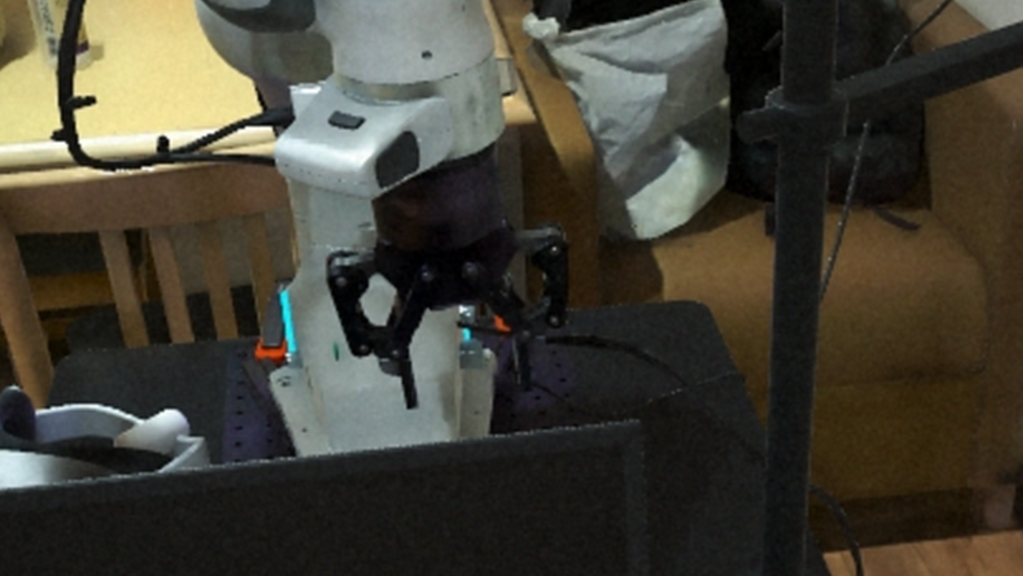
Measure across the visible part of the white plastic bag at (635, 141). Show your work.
Physical size ≈ 30.4 cm
Edges: (624, 20), (645, 237)
Size in the image = √((645 - 624)² + (237 - 20)²) = 218 px
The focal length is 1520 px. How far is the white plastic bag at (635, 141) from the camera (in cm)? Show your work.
Depth = focal length · physical size / size in the image = 1520 · 30.4 / 218 = 212.0 cm
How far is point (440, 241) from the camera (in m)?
0.840
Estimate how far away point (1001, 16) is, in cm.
225.0
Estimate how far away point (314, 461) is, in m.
0.684
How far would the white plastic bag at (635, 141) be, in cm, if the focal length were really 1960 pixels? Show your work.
Depth = focal length · physical size / size in the image = 1960 · 30.4 / 218 = 273.3 cm
